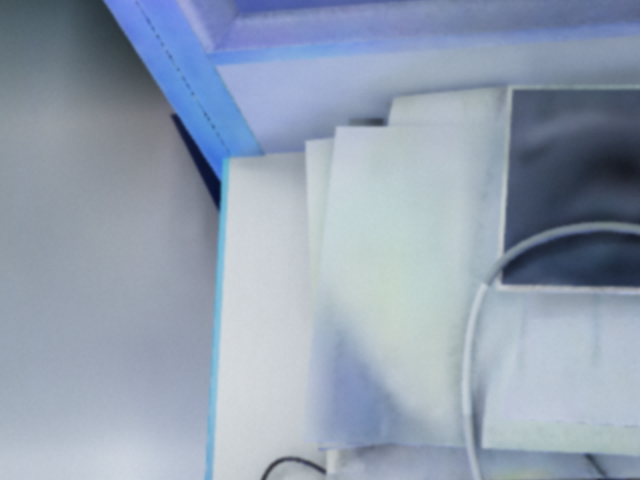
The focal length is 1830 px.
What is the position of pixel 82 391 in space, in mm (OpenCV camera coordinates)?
(-256, 163, 1982)

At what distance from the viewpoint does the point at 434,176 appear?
3.542 feet

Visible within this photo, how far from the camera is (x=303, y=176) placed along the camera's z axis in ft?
3.888

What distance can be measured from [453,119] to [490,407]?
182 millimetres

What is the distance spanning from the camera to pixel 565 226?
100.7 cm

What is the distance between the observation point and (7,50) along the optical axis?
216.2cm

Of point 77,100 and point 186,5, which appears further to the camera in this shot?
point 77,100

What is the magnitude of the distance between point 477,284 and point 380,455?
12.4 cm

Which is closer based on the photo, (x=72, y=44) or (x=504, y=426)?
(x=504, y=426)

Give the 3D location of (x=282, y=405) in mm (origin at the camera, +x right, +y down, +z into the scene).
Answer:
(-23, 102, 1130)

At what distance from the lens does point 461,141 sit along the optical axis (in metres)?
1.084

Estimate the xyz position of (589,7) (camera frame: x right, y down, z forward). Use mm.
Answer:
(150, -129, 1012)

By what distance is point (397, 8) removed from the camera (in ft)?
3.375

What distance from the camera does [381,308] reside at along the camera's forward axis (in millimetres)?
1057

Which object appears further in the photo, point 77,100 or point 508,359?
point 77,100

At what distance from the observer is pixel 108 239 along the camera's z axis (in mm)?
2044

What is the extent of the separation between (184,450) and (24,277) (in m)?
0.283

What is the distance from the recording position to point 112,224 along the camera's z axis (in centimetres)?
204.9

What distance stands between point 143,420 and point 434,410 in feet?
3.175

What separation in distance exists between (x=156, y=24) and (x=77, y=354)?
1.011 meters

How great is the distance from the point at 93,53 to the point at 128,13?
1129mm
